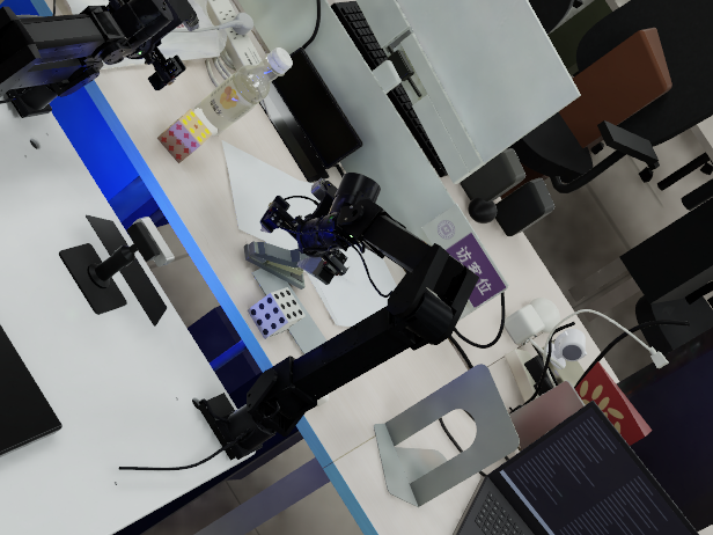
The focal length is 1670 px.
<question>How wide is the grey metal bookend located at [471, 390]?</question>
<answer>0.16 m</answer>
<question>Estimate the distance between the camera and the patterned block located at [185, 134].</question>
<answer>2.78 m</answer>
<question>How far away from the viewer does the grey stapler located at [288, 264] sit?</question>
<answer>2.82 m</answer>
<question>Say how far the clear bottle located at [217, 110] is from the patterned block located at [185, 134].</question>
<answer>0.13 m</answer>
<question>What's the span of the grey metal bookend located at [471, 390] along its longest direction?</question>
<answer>0.24 m</answer>
